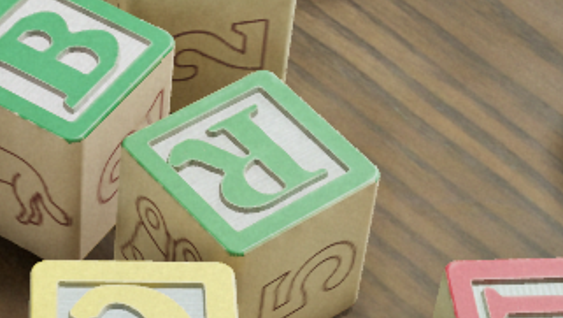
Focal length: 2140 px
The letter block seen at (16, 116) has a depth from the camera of 329 mm.
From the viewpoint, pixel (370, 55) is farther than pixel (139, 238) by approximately 57 mm.
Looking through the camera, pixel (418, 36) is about 396 mm away.
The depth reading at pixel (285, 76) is 378 mm.
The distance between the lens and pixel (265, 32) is 367 mm.
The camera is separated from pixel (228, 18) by 362 mm.
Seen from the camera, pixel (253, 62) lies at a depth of 371 mm.
